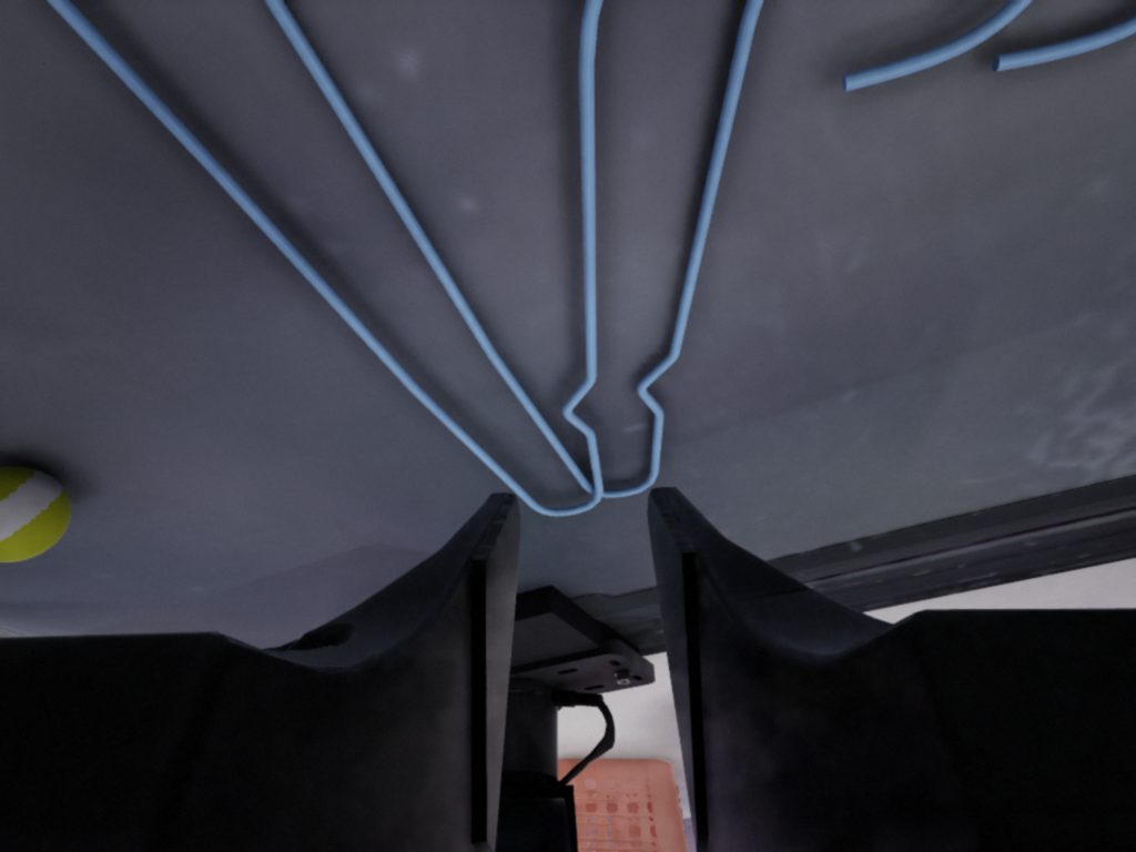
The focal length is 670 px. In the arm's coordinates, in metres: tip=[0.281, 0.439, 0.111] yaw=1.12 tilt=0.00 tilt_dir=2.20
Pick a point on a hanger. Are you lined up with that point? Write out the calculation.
Hanger: pixel (269, 226)
Going straight down, the gripper lands at: (573, 219)
Error right in the image ≈ -0.090 m
Error up in the image ≈ 0.009 m
Image right, in the arm's axes = (cos(yaw), sin(yaw)) = (cos(1.12), sin(1.12)) = (0.436, 0.900)
Image up, in the arm's axes = (-sin(yaw), cos(yaw)) = (-0.900, 0.436)
Move = error right × image right + error up × image up = -0.090 × (0.436, 0.900) + 0.009 × (-0.900, 0.436) = (-0.047, -0.077) m
Target = tip + move = (0.281, 0.439) + (-0.047, -0.077) = (0.234, 0.362) m
Distance to move = √((-0.047)² + (-0.077)²) = 0.090 m
Lined up (within 0.02 m)? 0.090 ≥ 0.02, so no
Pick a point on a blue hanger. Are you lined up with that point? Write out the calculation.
Blue hanger: pixel (375, 166)
Going straight down, the gripper lands at: (573, 219)
Error right in the image ≈ -0.055 m
Error up in the image ≈ 0.024 m
Image right, in the arm's axes = (cos(yaw), sin(yaw)) = (cos(1.12), sin(1.12)) = (0.436, 0.900)
Image up, in the arm's axes = (-sin(yaw), cos(yaw)) = (-0.900, 0.436)
Move = error right × image right + error up × image up = -0.055 × (0.436, 0.900) + 0.024 × (-0.900, 0.436) = (-0.046, -0.039) m
Target = tip + move = (0.281, 0.439) + (-0.046, -0.039) = (0.235, 0.400) m
Distance to move = √((-0.046)² + (-0.039)²) = 0.060 m
Lined up (within 0.02 m)? 0.060 ≥ 0.02, so no
